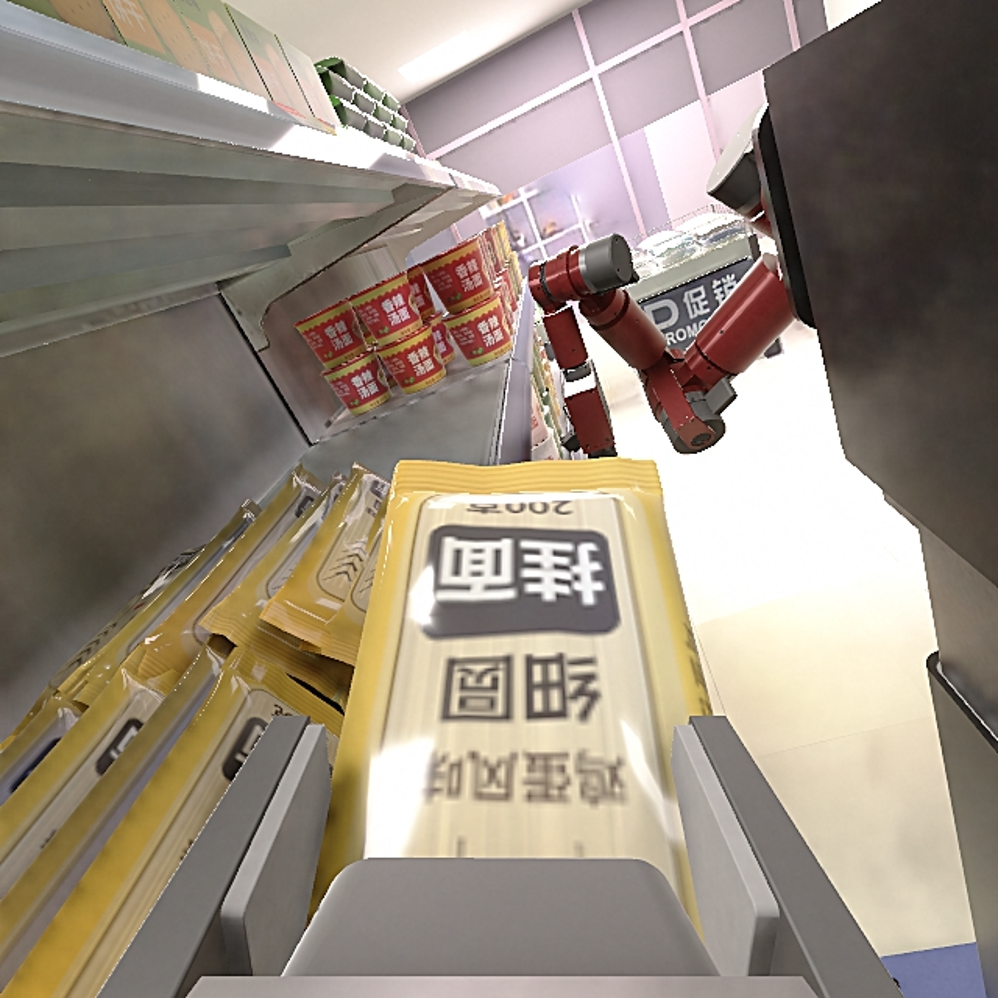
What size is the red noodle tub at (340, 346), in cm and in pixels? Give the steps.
Real size ~ 9.5 cm
Edges: (320, 312), (345, 363)
Apparent size = sqrt((345 - 320)**2 + (363 - 312)**2) = 57 px
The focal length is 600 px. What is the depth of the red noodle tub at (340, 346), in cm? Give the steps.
Distance from the camera = focal length * real size / apparent size = 600 * 9.5 / 57 = 100.0 cm
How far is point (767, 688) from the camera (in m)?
1.55
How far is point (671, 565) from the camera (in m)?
0.15
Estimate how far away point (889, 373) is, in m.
0.40
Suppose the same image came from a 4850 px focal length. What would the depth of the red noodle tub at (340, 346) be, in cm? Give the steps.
Distance from the camera = focal length * real size / apparent size = 4850 * 9.5 / 57 = 808.3 cm
